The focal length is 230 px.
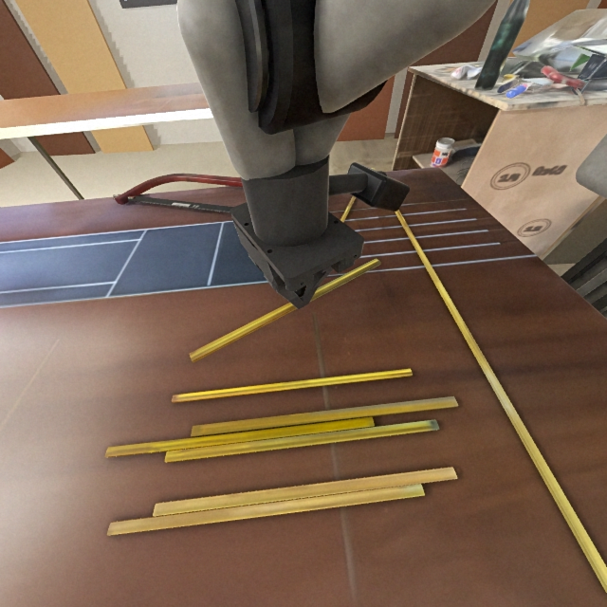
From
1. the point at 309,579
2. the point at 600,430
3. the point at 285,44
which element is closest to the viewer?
the point at 285,44

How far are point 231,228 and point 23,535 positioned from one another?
411 millimetres

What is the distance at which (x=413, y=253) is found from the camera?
1.150 ft

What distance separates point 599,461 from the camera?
0.605 feet

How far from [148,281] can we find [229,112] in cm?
33.1

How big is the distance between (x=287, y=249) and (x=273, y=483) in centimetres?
18.9

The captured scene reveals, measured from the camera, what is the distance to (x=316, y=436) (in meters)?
0.20

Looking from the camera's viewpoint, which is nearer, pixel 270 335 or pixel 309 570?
pixel 309 570

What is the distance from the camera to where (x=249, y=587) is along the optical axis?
153 millimetres

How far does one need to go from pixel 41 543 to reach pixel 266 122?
1.062 ft

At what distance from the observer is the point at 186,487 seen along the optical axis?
0.615 ft

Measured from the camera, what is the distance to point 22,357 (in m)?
0.27

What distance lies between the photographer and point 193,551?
16.4 centimetres

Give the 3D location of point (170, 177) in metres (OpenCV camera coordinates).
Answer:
(-0.318, -0.300, 0.537)

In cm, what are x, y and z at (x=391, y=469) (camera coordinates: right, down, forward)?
(7.3, 13.8, 18.8)

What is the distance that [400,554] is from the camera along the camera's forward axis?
15.9 centimetres

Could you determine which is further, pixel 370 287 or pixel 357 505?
pixel 370 287

